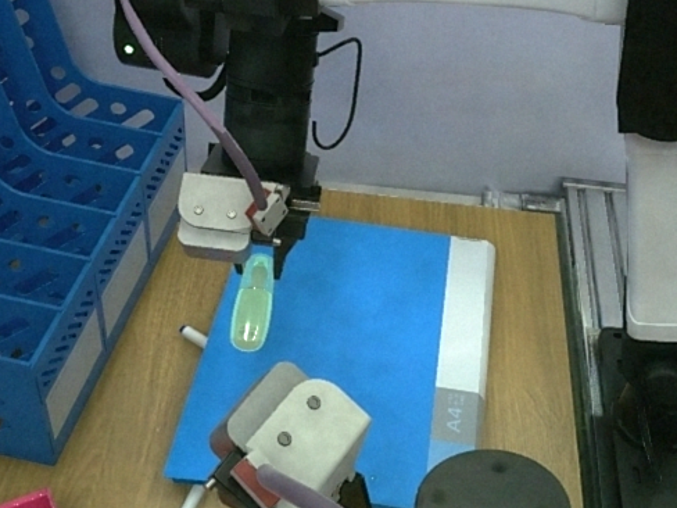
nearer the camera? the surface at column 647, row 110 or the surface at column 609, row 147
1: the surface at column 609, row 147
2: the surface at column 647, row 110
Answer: 2
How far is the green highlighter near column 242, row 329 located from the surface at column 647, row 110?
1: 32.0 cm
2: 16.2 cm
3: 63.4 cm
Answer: 1
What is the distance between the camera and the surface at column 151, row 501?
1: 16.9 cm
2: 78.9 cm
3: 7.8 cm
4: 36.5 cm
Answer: 2
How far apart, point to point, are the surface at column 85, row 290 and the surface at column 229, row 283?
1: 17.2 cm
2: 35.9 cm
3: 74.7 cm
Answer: 1
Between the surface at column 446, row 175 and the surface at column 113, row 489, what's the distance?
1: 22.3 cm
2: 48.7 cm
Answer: 2
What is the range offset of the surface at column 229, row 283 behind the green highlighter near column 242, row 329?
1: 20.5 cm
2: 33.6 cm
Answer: 1
